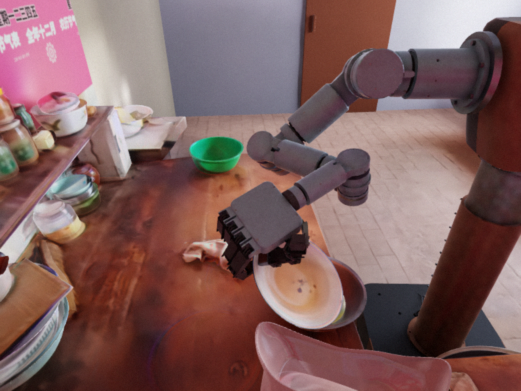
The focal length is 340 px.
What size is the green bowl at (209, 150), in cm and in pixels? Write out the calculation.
Physical size ≈ 19.3 cm
Edge pixels: (190, 155), (240, 155)
Size in pixels = 240 - 190 = 50 px
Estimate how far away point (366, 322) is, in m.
1.306
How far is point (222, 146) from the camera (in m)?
1.472
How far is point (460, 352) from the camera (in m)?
0.697
